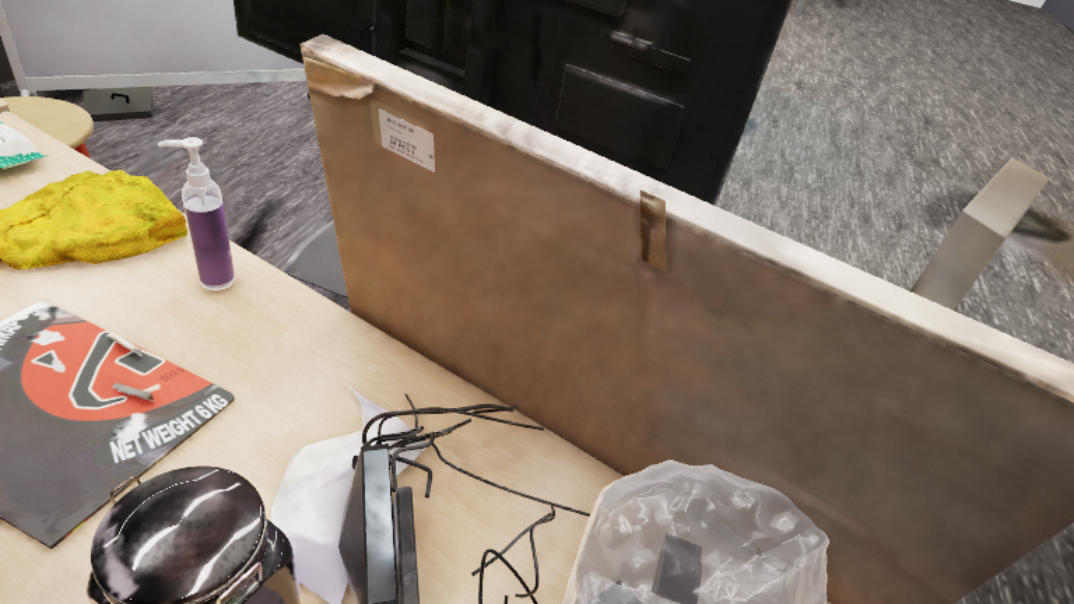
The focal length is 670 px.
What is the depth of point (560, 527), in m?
0.72
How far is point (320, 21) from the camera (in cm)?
178.4
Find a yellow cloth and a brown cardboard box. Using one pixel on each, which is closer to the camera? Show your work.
Yellow cloth: pixel (140, 217), depth: about 93.8 cm
Brown cardboard box: pixel (788, 343), depth: about 52.8 cm
Comparison: 52.8 < 93.8
Closer: brown cardboard box
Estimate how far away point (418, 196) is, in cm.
68.9
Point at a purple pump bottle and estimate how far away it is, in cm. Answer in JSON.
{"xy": [211, 269], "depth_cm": 88.6}
